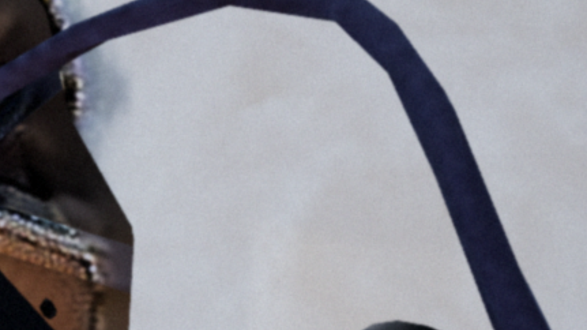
In this image, the depth of the surface at (432, 45) is roughly 0.624 metres.
In this image, the depth of the surface at (354, 266) is roughly 0.572 metres.
In this image, the depth of the surface at (384, 146) is roughly 0.592 metres.
In this image, the depth of the surface at (259, 237) is roughly 0.569 metres.
In this image, the depth of the surface at (277, 168) is roughly 0.574 metres.
In this image, the depth of the surface at (405, 45) is roughly 0.340 metres.
